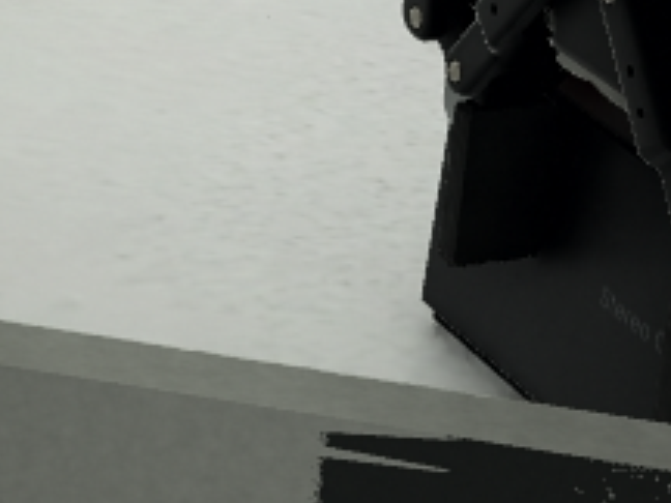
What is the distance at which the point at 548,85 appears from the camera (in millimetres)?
777

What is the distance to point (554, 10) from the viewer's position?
2.409 ft

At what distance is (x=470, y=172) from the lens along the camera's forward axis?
0.773 metres

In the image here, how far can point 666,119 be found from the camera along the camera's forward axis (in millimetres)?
690

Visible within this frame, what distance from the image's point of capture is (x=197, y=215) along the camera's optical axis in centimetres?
88.7

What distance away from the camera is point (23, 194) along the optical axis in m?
0.885

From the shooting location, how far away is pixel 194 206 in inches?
35.15

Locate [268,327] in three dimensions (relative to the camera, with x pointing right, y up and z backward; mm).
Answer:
(-16, -19, -830)

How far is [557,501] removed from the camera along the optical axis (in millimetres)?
557

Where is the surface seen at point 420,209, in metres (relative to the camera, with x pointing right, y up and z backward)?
(0.023, 0.011, -0.912)

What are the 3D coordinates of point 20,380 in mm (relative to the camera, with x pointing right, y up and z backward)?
(-54, -22, -581)

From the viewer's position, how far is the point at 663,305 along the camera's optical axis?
74.8 centimetres
